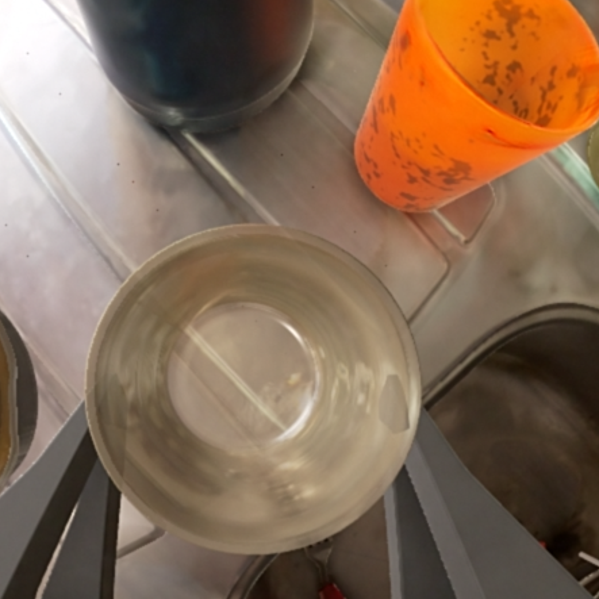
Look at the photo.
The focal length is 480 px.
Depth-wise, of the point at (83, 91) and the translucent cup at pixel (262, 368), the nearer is the translucent cup at pixel (262, 368).
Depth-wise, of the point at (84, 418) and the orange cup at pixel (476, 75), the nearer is the point at (84, 418).
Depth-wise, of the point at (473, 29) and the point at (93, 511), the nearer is the point at (93, 511).
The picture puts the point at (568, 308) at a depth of 25 cm.
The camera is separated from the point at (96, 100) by 23 cm.
